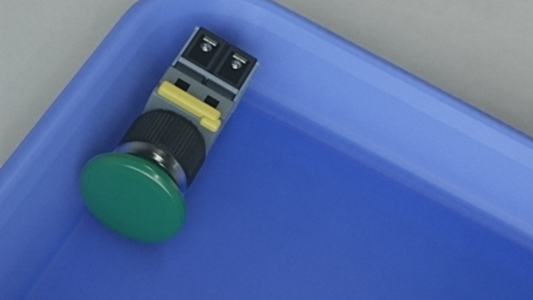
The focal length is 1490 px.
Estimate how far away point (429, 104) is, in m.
0.57
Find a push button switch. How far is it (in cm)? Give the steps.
Pixel: (190, 87)
Opposite edges: (113, 231), (224, 40)
Apparent span = √((224 − 113)² + (231 − 40)²) = 221 px
Actual span ≈ 8.3 cm
Depth = focal length × actual span ÷ apparent span = 1490 × 8.3 ÷ 221 = 56.0 cm
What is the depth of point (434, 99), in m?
0.57
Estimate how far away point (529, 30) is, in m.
0.67
